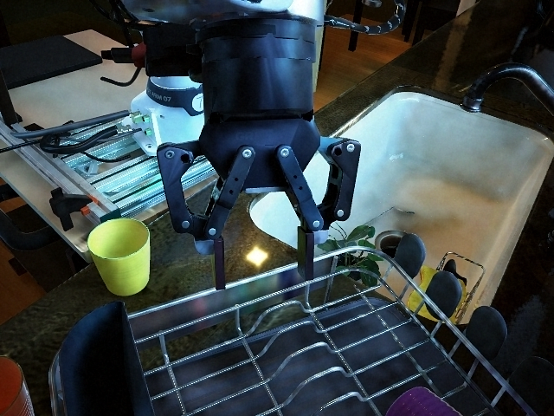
Of the yellow-green cup at pixel (x=115, y=263) and the cutlery caddy at pixel (x=84, y=357), nearest the camera position is the cutlery caddy.
The depth of the dark wire basket at pixel (x=471, y=296) is 74 centimeters.
Of the pair the point at (x=485, y=229) and the dark faucet spout at pixel (x=536, y=87), the one farther out is the point at (x=485, y=229).
Along the viewing axis, the point at (x=83, y=195) lies beyond the point at (x=125, y=292) by 23 centimeters.
